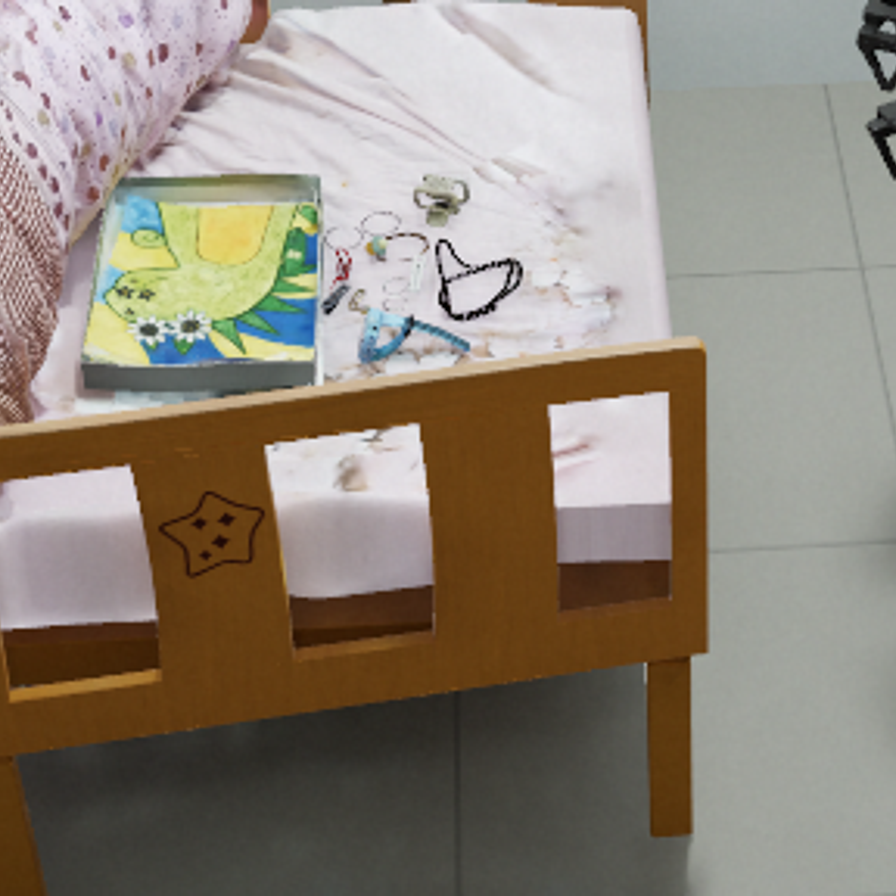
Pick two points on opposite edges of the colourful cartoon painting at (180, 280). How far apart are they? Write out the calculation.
Actual span ≈ 24.8 cm
Edges: (99, 282), (316, 278)
Span in pixels = √((316 - 99)² + (282 - 278)²) = 217 px
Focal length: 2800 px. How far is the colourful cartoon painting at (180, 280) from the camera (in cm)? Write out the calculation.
Depth = focal length × actual span / span in pixels = 2800 × 24.8 / 217 = 320.0 cm
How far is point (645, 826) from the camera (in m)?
3.27
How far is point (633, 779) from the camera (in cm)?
332.4
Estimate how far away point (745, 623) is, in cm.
353.1
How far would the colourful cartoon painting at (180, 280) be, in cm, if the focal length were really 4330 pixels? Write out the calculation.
Depth = focal length × actual span / span in pixels = 4330 × 24.8 / 217 = 494.9 cm
